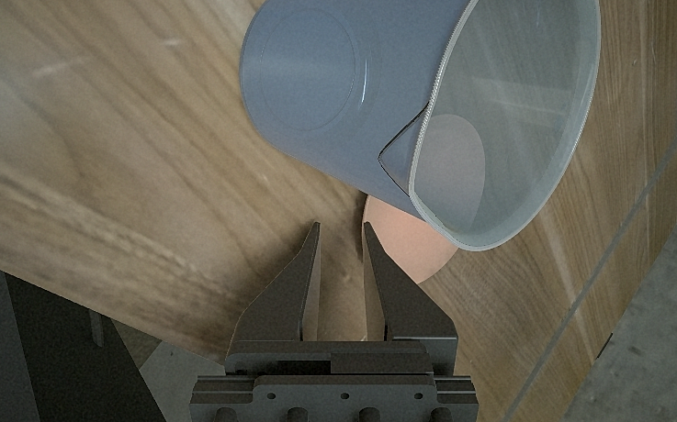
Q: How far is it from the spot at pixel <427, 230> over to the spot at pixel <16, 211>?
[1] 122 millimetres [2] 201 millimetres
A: [2] 201 millimetres
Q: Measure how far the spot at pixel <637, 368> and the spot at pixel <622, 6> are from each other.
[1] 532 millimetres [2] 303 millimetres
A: [1] 532 millimetres
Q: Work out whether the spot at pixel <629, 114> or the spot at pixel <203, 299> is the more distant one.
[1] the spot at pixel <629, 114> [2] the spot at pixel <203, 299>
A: [1] the spot at pixel <629, 114>
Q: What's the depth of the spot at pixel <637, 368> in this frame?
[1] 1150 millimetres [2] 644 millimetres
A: [2] 644 millimetres
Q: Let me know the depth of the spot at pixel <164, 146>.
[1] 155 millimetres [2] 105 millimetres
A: [1] 155 millimetres
